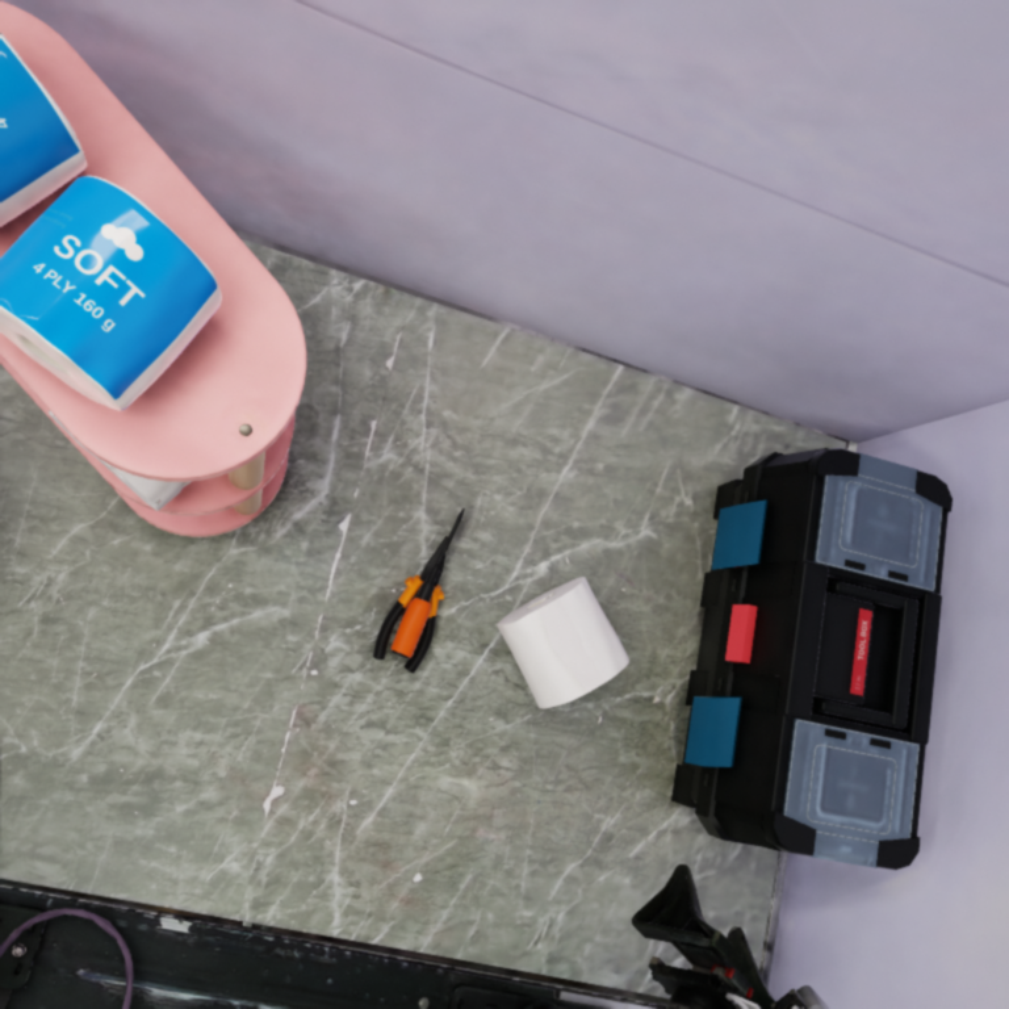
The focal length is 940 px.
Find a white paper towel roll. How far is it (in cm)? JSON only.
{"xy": [565, 636], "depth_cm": 96.6}
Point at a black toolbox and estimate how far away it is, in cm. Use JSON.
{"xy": [800, 758], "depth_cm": 90.9}
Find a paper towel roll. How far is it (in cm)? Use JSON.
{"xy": [99, 241], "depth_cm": 55.3}
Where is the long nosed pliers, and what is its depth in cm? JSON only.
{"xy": [403, 602], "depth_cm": 101.8}
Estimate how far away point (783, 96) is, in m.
0.649
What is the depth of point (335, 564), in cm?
102.1
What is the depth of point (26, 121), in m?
0.565
